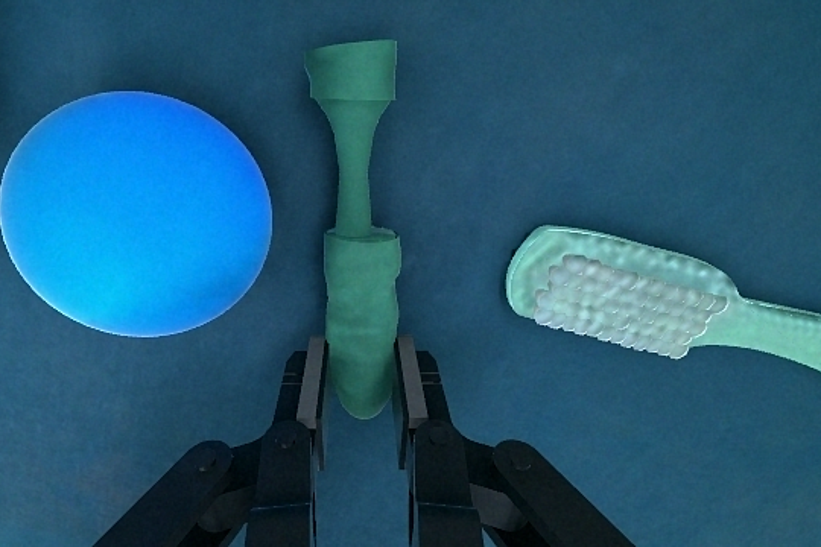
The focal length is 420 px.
### Give the sideways, vertical and forward/back distances from the fingertips to the light green brush.
Right 9.5 cm; up 2.5 cm; forward 0.6 cm

